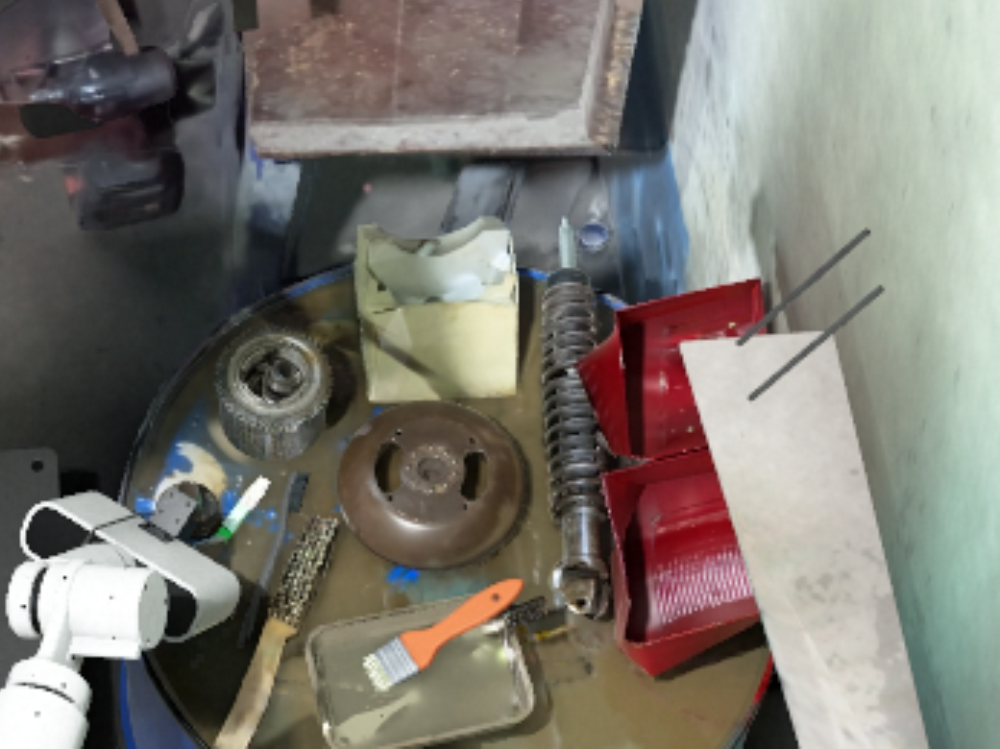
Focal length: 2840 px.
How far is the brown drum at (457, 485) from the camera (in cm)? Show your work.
Physical span ≈ 16.0 cm
Opposite edges: (337, 485), (524, 485)
Apparent span = 524 - 337 = 187 px
Depth = focal length * physical span / apparent span = 2840 * 16.0 / 187 = 243.0 cm
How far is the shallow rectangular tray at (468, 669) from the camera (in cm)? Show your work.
Physical span ≈ 17.2 cm
Opposite edges: (317, 697), (521, 654)
Apparent span = sqrt((521 - 317)^2 + (697 - 654)^2) = 208 px
Depth = focal length * physical span / apparent span = 2840 * 17.2 / 208 = 234.8 cm
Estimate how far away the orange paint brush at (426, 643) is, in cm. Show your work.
Physical span ≈ 14.7 cm
Opposite edges: (372, 676), (524, 585)
Apparent span = sqrt((524 - 372)^2 + (676 - 585)^2) = 177 px
Depth = focal length * physical span / apparent span = 2840 * 14.7 / 177 = 235.9 cm
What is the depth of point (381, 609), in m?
2.405
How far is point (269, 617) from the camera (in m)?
2.387
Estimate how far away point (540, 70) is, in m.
2.615
